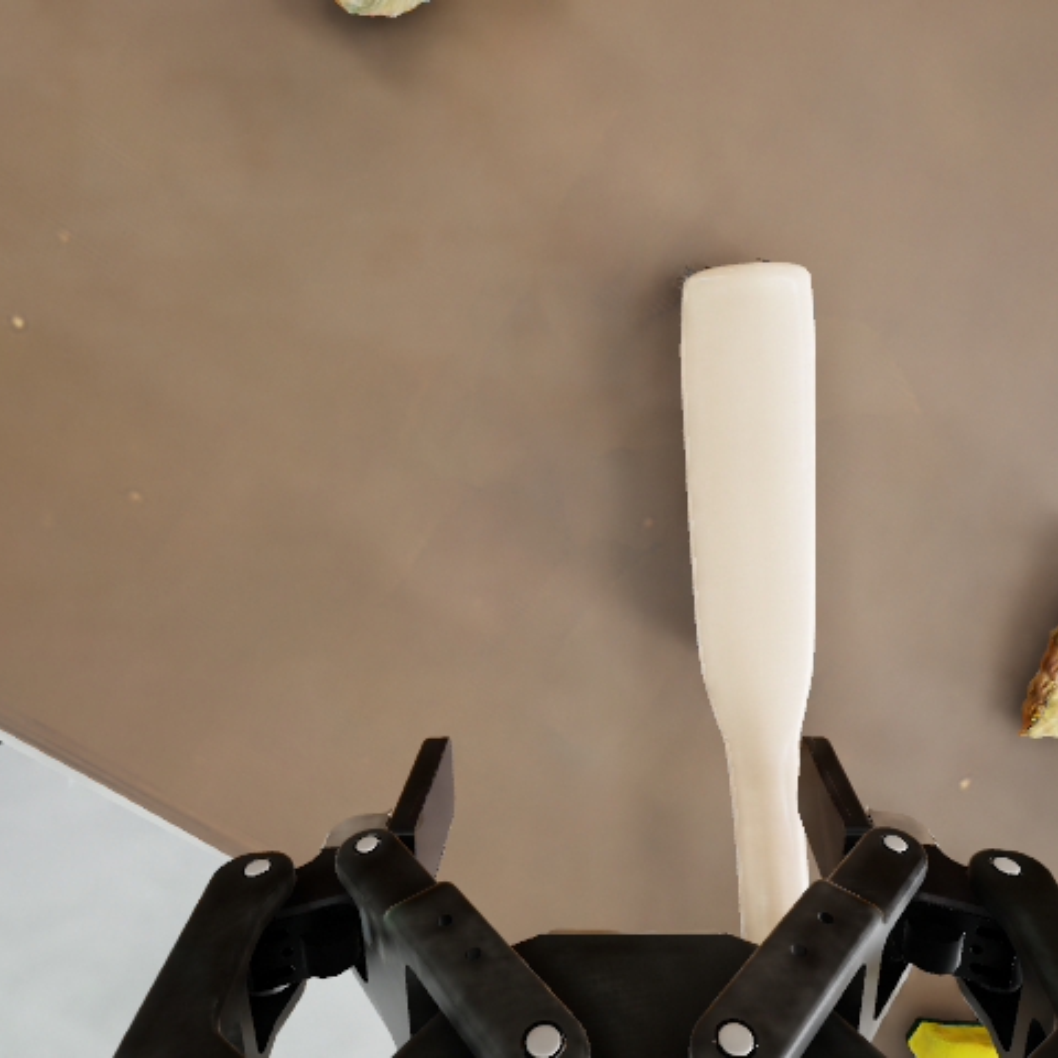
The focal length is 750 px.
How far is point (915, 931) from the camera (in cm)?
13.5
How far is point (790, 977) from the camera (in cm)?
10.8
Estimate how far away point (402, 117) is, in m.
0.246
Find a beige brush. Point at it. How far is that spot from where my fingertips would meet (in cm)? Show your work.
Where the fingertips would meet: at (625, 742), depth ≈ 20.1 cm
Beige brush: at (741, 333), depth ≈ 21.2 cm
Forward = object depth - fingertip depth = 21.2 - 20.1 = 1.1 cm
Right of the fingertips ≈ 3.3 cm
Down from the fingertips ≈ -11.2 cm
Straight-line distance = √(forward² + right² + down²) = √(1.1² + 3.3² + (-11.2)²) = 11.7 cm
